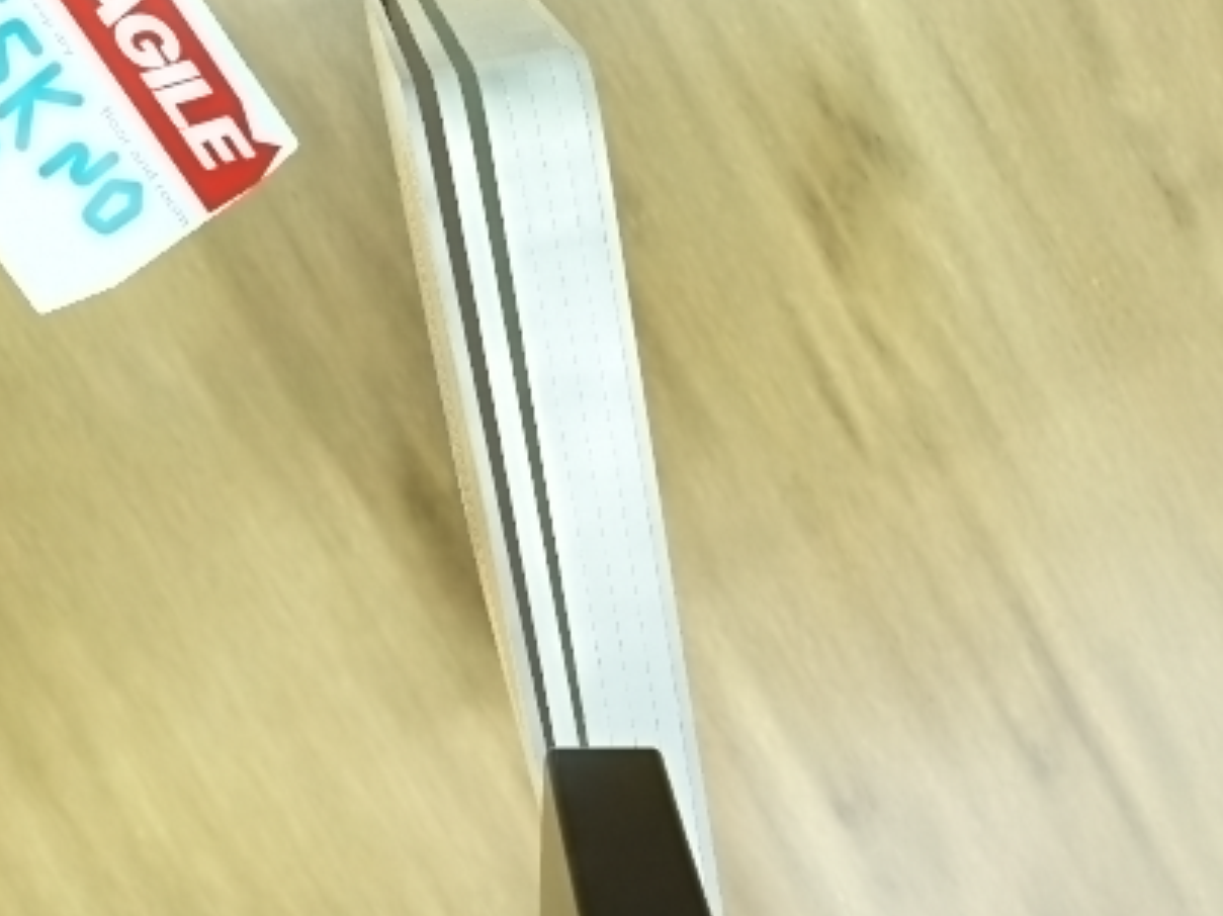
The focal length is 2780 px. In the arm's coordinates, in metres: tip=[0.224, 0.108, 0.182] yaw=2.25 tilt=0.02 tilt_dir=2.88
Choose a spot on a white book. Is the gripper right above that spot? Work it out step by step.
White book: pixel (532, 253)
Going straight down, the gripper lands at: (193, 323)
Offset right in the image ≈ 0.030 m
Offset up in the image ≈ 0.030 m
Image right, in the arm's axes = (cos(yaw), sin(yaw)) = (cos(2.25), sin(2.25)) = (-0.628, 0.778)
Image up, in the arm's axes = (-sin(yaw), cos(yaw)) = (-0.778, -0.628)
Move = offset right · image right + offset up · image up = 0.030 · (-0.628, 0.778) + 0.030 · (-0.778, -0.628) = (-0.042, 0.005) m
New position = tip + move = (0.224, 0.108) + (-0.042, 0.005) = (0.182, 0.113) m
Distance to move = √((-0.042)² + 0.005²) = 0.042 m
Lined up (within 0.02 m)? 0.042 ≥ 0.02, so no
